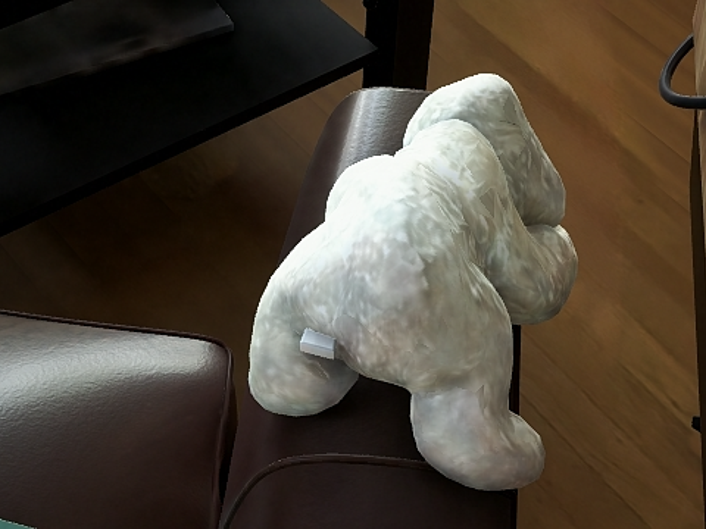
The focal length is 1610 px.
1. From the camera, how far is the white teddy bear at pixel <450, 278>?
About 65 cm
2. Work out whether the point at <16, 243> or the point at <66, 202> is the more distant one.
The point at <16, 243>
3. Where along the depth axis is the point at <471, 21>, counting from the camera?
About 195 cm
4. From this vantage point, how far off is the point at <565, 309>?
About 162 cm
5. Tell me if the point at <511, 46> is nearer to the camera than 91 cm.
No
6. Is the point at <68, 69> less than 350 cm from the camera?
Yes
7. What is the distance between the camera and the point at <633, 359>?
About 158 cm
